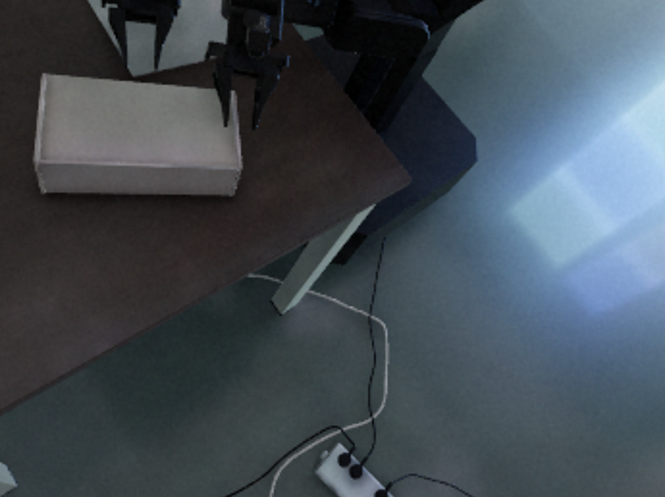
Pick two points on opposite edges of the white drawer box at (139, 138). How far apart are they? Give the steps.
True size ≈ 15.6 cm
Endpoints: (135, 194), (144, 83)
Size in the image = √((144 - 135)² + (194 - 83)²) = 111 px
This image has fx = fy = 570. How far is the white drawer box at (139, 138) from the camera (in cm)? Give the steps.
Depth = focal length · true size / size in the image = 570 · 15.6 / 111 = 80.1 cm
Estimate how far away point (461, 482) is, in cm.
152.8
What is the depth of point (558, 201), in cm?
217.6
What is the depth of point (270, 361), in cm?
148.7
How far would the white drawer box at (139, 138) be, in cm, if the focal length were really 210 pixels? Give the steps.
Depth = focal length · true size / size in the image = 210 · 15.6 / 111 = 29.5 cm
